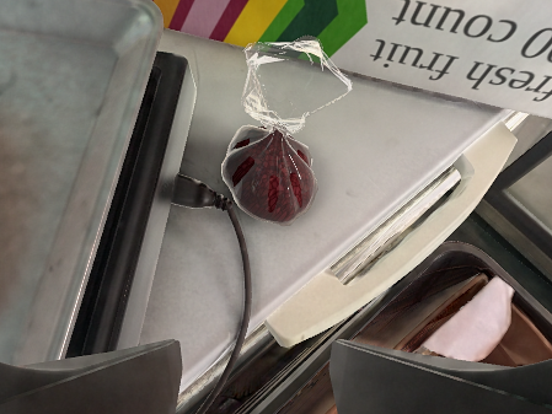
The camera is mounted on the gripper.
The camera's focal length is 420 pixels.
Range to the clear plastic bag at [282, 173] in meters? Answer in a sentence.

From the lens, the clear plastic bag at [282, 173] is about 0.284 meters away.

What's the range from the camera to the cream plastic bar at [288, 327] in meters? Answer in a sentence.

In camera coordinates, the cream plastic bar at [288, 327] has a depth of 0.310 meters.

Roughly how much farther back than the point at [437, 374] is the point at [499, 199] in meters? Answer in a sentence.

Taking the point at [437, 374] as the reference, the point at [499, 199] is farther away by 1.221 meters.

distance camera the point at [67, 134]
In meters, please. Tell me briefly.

The depth of the point at [67, 134] is 0.206 meters.

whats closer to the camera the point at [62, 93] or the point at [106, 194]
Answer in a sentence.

Weighing the point at [62, 93] against the point at [106, 194] for camera distance, the nearer is the point at [106, 194].

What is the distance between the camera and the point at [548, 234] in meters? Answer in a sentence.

The range from the camera to the point at [548, 234] is 1.210 meters.

